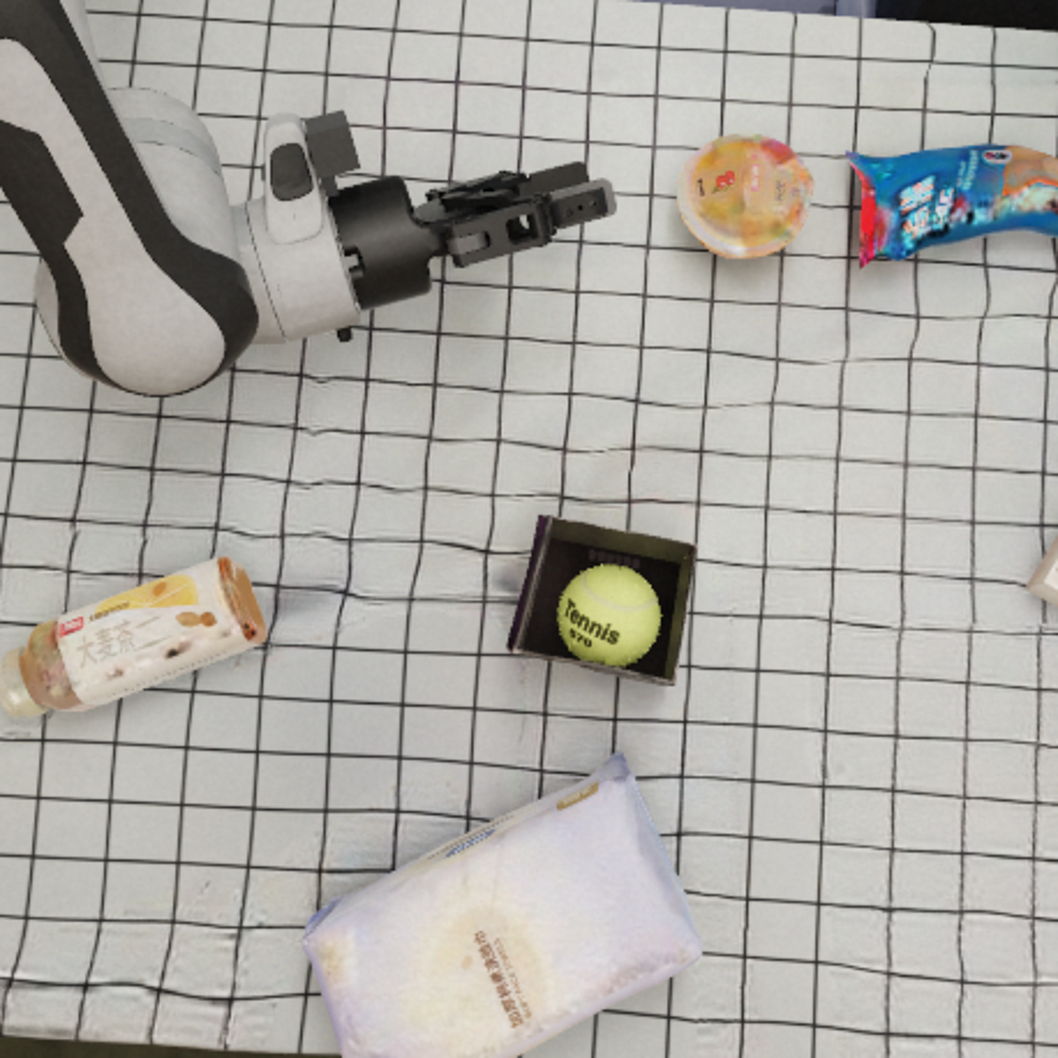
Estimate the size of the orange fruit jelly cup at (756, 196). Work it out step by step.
Physical size ≈ 9.1 cm
Endpoints: (676, 196), (810, 196)
Size in pixels = 810 - 676 = 134 px
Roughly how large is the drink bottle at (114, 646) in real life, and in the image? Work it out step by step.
Physical size ≈ 15.6 cm
Endpoints: (25, 681), (255, 594)
Size in pixels = sqrt((255 - 25)^2 + (681 - 594)^2) = 246 px
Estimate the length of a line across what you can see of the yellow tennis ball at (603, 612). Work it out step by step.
Physical size ≈ 6.7 cm
Endpoints: (559, 604), (660, 624)
Size in pixels = sqrt((660 - 559)^2 + (624 - 604)^2) = 103 px
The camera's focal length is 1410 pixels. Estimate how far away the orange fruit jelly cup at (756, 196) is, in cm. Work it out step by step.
Distance from the camera = focal length * physical size / size in pixels = 1410 * 9.1 / 134 = 95.8 cm
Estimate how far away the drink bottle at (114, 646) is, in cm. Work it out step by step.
Distance from the camera = focal length * physical size / size in pixels = 1410 * 15.6 / 246 = 89.4 cm
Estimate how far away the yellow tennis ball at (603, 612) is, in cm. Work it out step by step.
Distance from the camera = focal length * physical size / size in pixels = 1410 * 6.7 / 103 = 91.7 cm
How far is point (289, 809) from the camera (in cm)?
94.5
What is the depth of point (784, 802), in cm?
94.5
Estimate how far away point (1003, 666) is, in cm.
95.8
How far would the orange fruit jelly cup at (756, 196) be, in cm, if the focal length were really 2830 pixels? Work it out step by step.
Distance from the camera = focal length * physical size / size in pixels = 2830 * 9.1 / 134 = 192.2 cm
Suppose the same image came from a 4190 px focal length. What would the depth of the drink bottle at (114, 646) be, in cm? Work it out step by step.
Distance from the camera = focal length * physical size / size in pixels = 4190 * 15.6 / 246 = 265.7 cm
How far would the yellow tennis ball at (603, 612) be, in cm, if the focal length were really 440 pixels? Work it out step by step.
Distance from the camera = focal length * physical size / size in pixels = 440 * 6.7 / 103 = 28.6 cm
